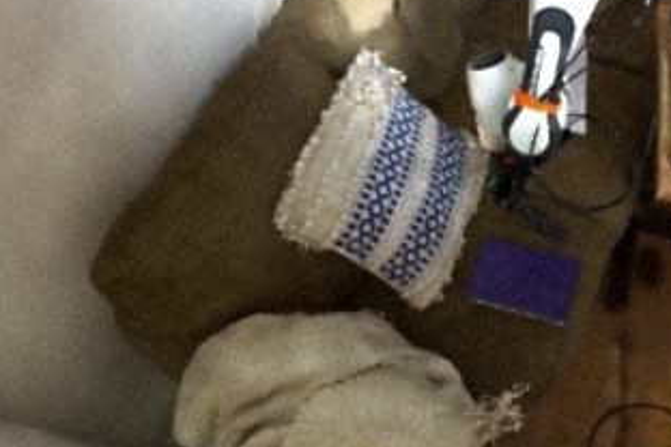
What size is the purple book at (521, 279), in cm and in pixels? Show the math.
True size ≈ 22.7 cm
Edges: (475, 268), (574, 293)
Size in the image = √((574 − 475)² + (293 − 268)²) = 102 px
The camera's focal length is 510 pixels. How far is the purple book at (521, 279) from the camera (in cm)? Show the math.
Distance = focal length × true size ÷ size in the image = 510 × 22.7 ÷ 102 = 113.5 cm
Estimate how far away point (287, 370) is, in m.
0.87
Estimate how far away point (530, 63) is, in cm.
64.9
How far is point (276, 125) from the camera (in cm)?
99.8
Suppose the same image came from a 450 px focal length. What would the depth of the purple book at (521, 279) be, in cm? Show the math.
Distance = focal length × true size ÷ size in the image = 450 × 22.7 ÷ 102 = 100.1 cm
